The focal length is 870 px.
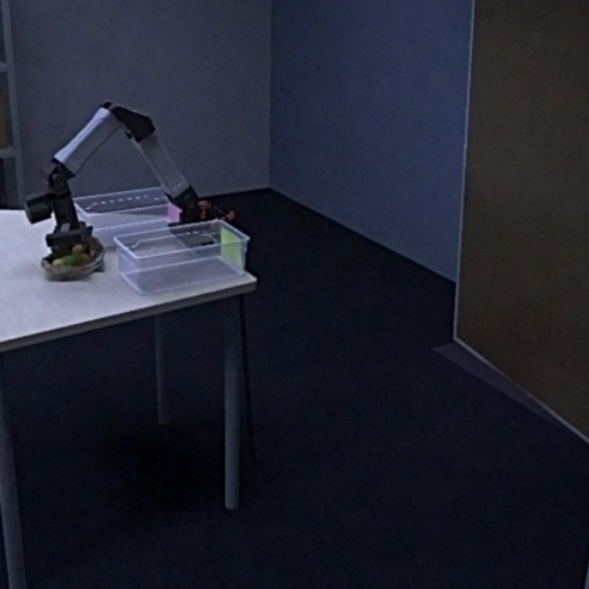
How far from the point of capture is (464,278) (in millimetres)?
3301

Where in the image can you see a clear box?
[163,263]

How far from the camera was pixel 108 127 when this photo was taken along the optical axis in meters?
2.21

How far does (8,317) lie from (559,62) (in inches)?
70.04

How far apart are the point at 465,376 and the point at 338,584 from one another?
1135 mm

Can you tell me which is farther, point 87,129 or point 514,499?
point 514,499

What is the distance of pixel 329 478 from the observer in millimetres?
2745

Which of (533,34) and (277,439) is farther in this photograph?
(277,439)

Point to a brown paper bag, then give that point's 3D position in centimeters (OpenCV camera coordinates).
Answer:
[60,268], at (-60.6, -6.9, 225.0)

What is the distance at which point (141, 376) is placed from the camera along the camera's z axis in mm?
3306

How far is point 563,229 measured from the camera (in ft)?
9.05

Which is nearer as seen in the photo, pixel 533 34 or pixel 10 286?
pixel 10 286

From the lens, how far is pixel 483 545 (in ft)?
8.12

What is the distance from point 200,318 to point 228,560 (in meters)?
1.55

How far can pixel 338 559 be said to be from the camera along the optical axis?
7.893 feet

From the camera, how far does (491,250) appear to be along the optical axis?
10.196 ft

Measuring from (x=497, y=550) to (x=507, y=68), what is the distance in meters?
1.51

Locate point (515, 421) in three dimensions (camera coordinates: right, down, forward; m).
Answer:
(0.764, 0.436, 3.037)

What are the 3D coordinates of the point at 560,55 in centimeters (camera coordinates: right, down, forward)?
(82.0, -73.5, 263.7)
